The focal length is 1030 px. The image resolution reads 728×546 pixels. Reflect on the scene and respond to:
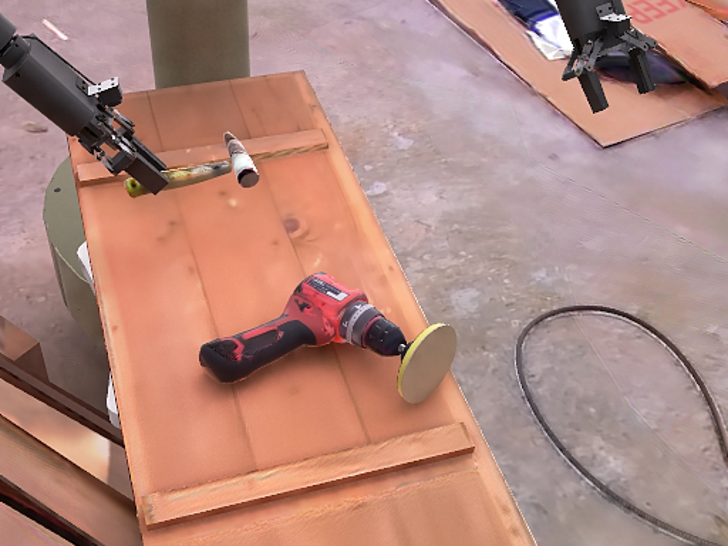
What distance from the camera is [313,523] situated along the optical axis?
1030mm

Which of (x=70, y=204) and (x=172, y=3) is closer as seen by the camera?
(x=172, y=3)

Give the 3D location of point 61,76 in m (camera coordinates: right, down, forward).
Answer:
(-0.331, -0.216, 1.130)

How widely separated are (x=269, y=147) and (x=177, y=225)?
7.63 inches

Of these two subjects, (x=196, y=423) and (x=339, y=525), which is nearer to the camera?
(x=339, y=525)

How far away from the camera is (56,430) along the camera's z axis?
1285 millimetres

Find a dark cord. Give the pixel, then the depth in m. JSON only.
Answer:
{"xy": [639, 511], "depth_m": 1.899}

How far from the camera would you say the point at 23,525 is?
1.074 meters

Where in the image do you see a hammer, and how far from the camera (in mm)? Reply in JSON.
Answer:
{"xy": [194, 177], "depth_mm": 1227}

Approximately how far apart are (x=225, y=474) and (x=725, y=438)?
50.88 inches

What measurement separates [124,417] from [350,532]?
28.0 cm

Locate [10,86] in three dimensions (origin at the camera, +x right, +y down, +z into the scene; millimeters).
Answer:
(-375, -199, 1095)

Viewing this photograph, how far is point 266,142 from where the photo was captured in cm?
145.6

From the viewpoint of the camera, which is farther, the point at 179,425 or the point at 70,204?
the point at 70,204

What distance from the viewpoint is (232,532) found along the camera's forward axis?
1.019 m

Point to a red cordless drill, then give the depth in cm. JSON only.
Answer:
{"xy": [241, 354], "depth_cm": 112.5}

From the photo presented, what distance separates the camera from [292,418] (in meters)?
1.123

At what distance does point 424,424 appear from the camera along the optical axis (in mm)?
1126

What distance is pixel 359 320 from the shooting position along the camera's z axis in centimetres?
115.5

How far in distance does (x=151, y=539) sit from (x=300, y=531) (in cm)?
14.6
